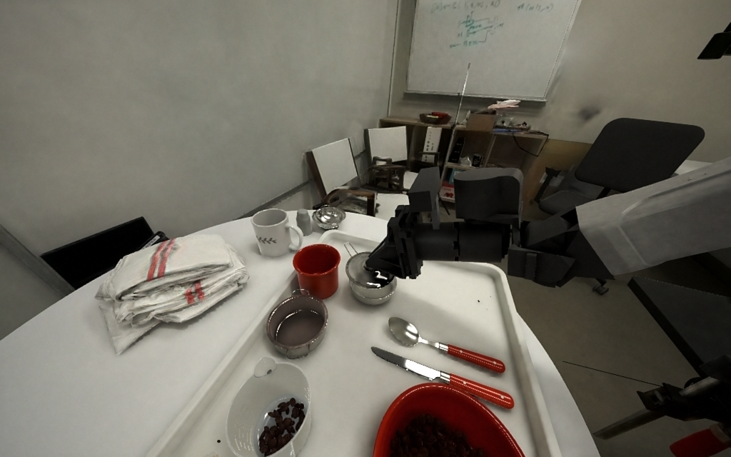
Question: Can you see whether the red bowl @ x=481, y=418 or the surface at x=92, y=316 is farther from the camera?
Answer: The surface at x=92, y=316

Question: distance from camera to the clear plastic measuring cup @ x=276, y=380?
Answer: 27.8cm

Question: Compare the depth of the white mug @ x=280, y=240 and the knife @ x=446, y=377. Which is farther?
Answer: The white mug

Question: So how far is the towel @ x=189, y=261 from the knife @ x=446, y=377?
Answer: 48.2cm

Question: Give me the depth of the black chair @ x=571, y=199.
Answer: 154.8cm

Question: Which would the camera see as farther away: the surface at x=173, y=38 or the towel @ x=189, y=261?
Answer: The surface at x=173, y=38

